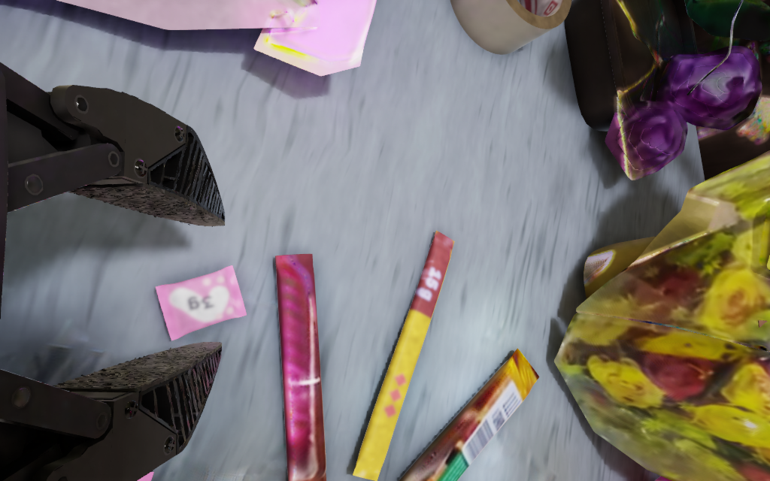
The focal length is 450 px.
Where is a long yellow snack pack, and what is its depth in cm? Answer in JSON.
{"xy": [406, 345], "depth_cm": 29.5}
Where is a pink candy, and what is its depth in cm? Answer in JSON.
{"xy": [184, 313], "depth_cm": 22.9}
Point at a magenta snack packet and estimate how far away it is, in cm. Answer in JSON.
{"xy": [296, 269], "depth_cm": 26.3}
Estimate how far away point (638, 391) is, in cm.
31.9
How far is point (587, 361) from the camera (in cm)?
34.4
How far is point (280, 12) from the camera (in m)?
0.241
